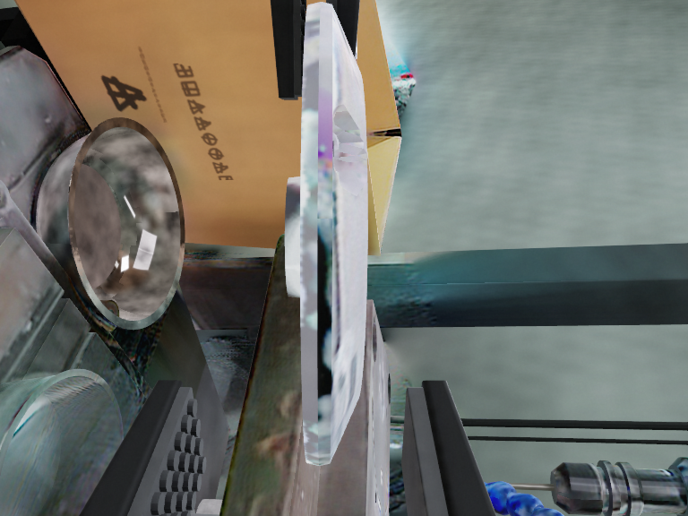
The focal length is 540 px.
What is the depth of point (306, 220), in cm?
10.9
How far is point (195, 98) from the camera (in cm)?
58.3
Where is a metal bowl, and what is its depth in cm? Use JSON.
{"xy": [98, 180], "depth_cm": 61.1}
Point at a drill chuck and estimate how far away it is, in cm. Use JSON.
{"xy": [626, 482], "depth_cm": 31.4}
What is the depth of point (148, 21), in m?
0.53
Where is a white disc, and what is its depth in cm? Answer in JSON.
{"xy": [328, 333], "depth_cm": 11.2}
